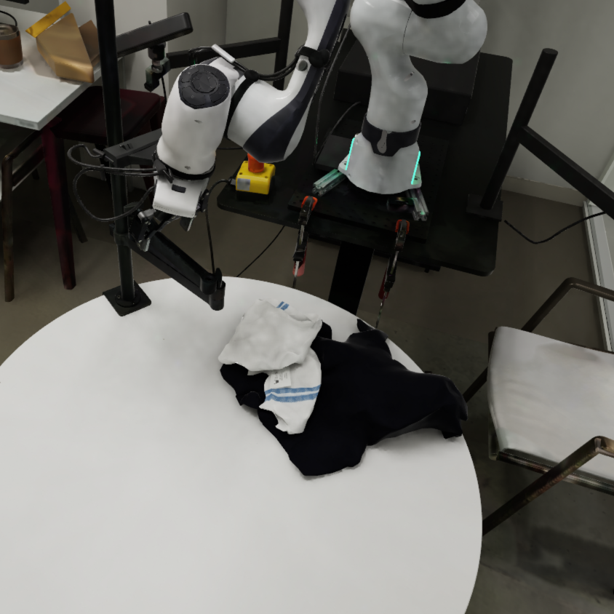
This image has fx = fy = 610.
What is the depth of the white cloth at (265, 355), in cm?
120.2
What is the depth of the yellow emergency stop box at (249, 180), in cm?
139.2
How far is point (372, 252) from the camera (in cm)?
136.0
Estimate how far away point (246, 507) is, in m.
0.98
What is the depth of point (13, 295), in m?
2.27
